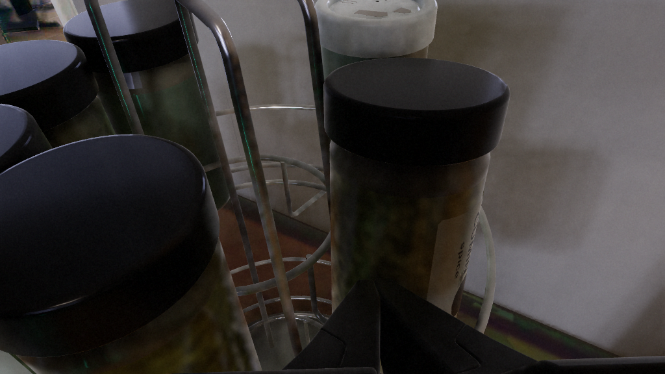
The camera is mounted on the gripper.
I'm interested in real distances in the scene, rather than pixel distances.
Going straight from point 84,26 to point 260,193 covers 10cm.
Of point 84,26 and point 118,317, the one sitting further away is point 84,26.
Ranking point 176,284 and point 260,193 by depth, the farther comes out as point 260,193.
As the crow flies, point 426,69 to point 195,226 is 7cm.
In this image, the depth of point 376,153 is roughly 9cm.
